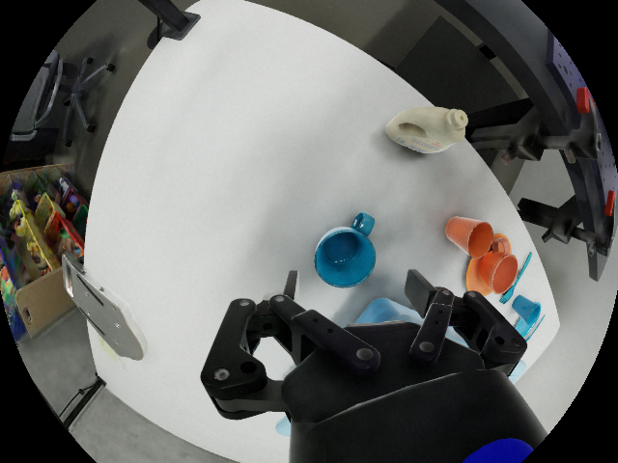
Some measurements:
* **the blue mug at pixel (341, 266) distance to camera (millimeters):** 235
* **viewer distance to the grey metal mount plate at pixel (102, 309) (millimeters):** 260
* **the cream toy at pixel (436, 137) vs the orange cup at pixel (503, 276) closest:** cream toy
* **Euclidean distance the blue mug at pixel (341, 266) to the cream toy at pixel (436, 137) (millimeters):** 163
